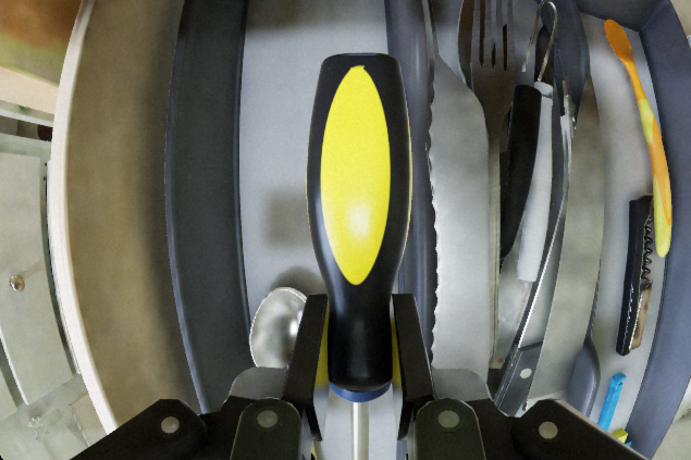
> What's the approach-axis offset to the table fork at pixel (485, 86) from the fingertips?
Around 81 mm.
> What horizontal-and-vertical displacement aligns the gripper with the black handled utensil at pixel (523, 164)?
83 mm to the right and 31 mm up.
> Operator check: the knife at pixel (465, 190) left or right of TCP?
Right.
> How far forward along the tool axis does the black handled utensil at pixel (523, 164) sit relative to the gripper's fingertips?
Around 73 mm.
